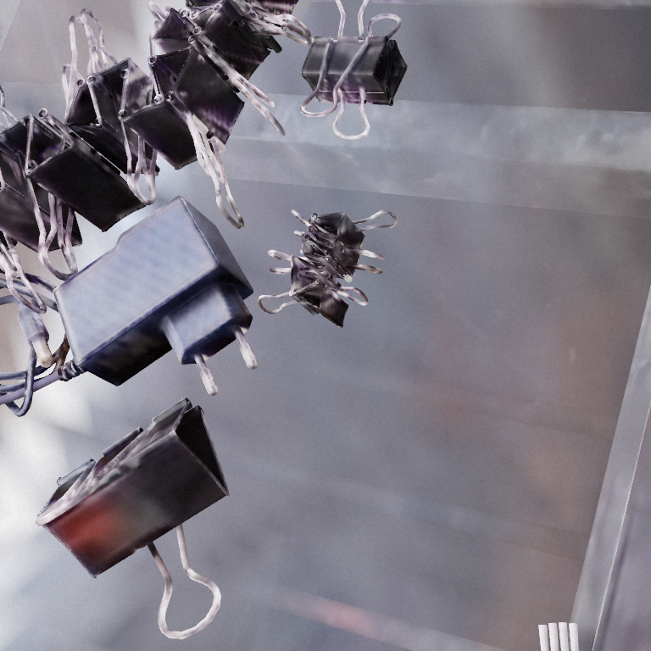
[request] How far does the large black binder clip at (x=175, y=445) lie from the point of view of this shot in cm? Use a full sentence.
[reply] From the lens, the large black binder clip at (x=175, y=445) is about 39.1 cm away.
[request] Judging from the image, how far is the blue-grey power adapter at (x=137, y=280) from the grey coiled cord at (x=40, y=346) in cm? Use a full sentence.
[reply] A straight line from the blue-grey power adapter at (x=137, y=280) to the grey coiled cord at (x=40, y=346) would be 5.2 cm long.
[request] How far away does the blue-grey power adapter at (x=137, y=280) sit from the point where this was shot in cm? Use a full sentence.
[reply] The z-distance from the camera to the blue-grey power adapter at (x=137, y=280) is 42.0 cm.
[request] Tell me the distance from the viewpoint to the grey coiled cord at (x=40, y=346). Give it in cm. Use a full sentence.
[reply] The image puts the grey coiled cord at (x=40, y=346) at a depth of 43.8 cm.
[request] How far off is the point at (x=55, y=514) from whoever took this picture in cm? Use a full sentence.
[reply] The camera is separated from the point at (x=55, y=514) by 35.8 cm.
